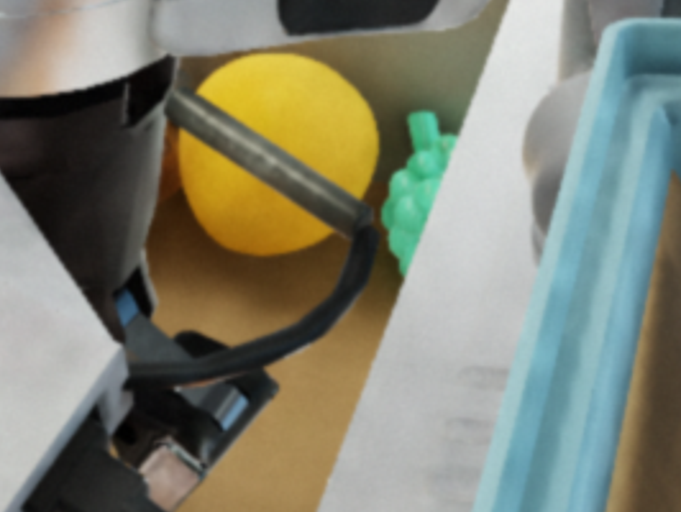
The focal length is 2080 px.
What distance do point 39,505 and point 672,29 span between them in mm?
126

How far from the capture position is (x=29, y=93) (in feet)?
1.114

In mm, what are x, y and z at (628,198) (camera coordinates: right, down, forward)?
(28, -6, 207)

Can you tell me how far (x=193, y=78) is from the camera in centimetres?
68.5

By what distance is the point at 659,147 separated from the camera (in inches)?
8.64

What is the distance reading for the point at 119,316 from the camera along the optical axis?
1.324 ft

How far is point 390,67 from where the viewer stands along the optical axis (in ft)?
2.183

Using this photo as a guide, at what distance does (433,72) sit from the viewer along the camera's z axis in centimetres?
66.3

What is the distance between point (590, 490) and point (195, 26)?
0.186 meters

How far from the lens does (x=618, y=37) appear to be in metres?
0.223

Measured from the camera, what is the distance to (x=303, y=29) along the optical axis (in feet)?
1.178

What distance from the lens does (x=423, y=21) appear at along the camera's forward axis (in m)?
0.370

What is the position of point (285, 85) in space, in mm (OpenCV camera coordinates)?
(-17, -52, 632)

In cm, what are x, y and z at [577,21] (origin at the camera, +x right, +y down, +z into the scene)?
(5.1, -5.0, 44.4)
